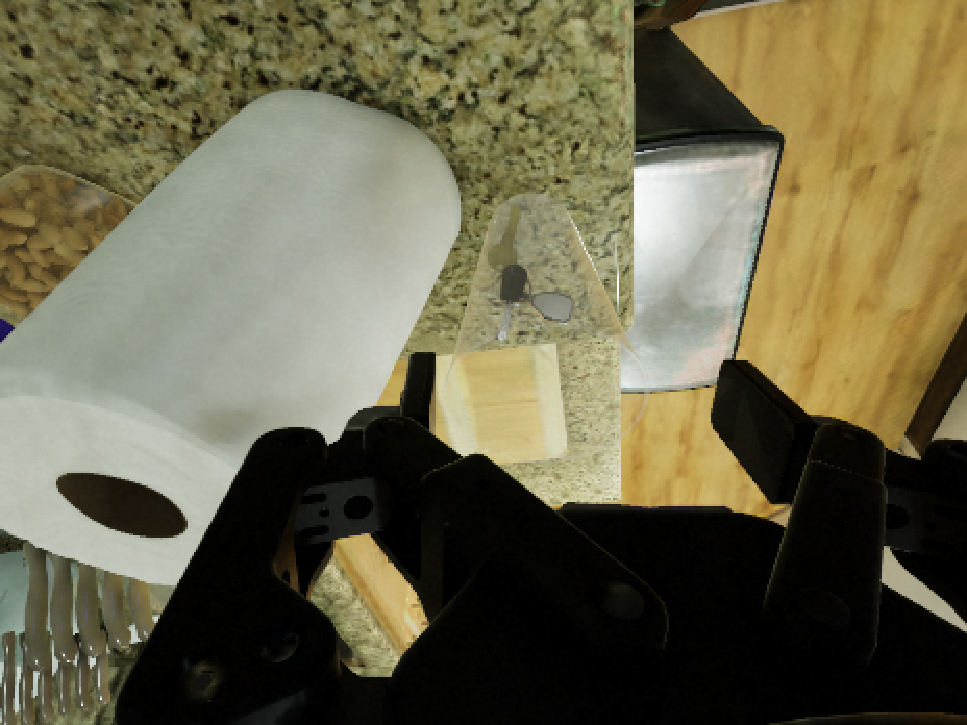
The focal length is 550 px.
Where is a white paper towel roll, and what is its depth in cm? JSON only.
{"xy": [165, 359], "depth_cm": 19.2}
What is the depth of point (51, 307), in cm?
20.2
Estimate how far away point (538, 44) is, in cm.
35.8
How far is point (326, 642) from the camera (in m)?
0.068
